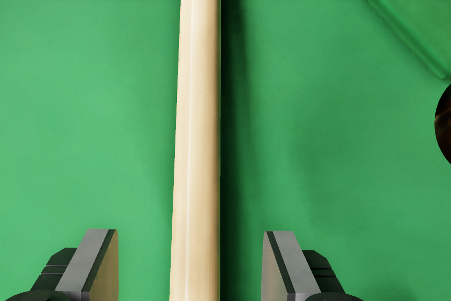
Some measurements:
> State whether the spot at pixel [432, 293] appears left or right of the gripper.
right
> Before approaching the spot at pixel [354, 86], how far must I move horizontally and vertically to be lined up?
5.1 centimeters to the right, then 4.0 centimeters up
> to get to the spot at pixel [410, 300], which way does the gripper go and how far on each axis
6.7 centimeters to the right, then 2.5 centimeters down, then 3.3 centimeters forward
> the depth at the spot at pixel [354, 86]?
about 19.0 centimeters
> In the gripper's frame of reference, is the spot at pixel [432, 293] up or down from the jaws' axis, and how much?
2.3 centimeters down
> how far do the fingers have to go forward to get to the spot at pixel [432, 293]
about 3.3 centimeters
